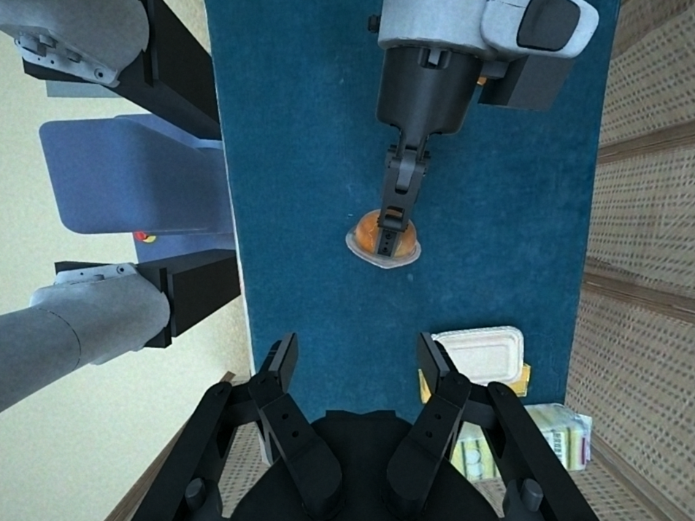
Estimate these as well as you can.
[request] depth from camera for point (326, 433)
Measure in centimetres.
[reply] 9.0 centimetres
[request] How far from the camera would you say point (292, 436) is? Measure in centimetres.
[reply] 8.3 centimetres
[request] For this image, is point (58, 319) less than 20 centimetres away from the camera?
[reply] no
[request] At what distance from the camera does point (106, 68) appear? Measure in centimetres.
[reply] 38.2 centimetres
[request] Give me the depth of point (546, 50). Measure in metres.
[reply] 0.133 metres
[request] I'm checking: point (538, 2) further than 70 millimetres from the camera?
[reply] yes
